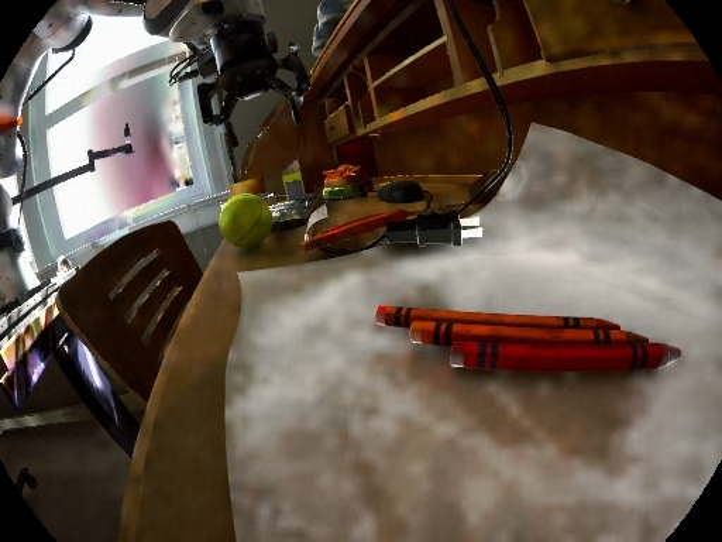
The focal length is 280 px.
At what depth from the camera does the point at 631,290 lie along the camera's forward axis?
8.7 centimetres

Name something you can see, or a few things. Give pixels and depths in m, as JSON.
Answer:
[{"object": "black power cord", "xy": [443, 229], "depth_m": 0.167}, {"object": "orange crayon", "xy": [401, 316], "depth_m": 0.101}, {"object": "wooden chair", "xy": [99, 273], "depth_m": 0.260}, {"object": "red crayon", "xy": [626, 357], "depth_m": 0.051}, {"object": "spatula", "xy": [343, 232], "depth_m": 0.212}, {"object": "green tennis ball", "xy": [237, 215], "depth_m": 0.267}]

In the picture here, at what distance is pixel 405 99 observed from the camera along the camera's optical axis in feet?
1.796

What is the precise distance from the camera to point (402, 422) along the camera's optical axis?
2.56 inches

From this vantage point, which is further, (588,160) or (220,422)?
(588,160)

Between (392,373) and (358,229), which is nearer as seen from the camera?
(392,373)

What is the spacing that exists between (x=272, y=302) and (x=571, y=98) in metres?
0.457

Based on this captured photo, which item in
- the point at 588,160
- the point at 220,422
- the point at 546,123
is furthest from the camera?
the point at 546,123

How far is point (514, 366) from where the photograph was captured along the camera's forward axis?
0.068 m

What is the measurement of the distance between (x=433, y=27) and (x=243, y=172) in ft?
2.465

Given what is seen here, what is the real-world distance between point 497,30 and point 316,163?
0.806m

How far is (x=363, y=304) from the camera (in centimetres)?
13.0

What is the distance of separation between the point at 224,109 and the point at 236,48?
8.3cm

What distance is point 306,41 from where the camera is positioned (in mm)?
851

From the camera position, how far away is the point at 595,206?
0.132 metres

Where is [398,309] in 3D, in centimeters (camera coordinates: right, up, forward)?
(1.4, -1.4, 10.3)

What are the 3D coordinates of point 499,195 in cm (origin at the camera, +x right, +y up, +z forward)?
(10.8, 5.8, 19.4)

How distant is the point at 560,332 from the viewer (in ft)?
0.226
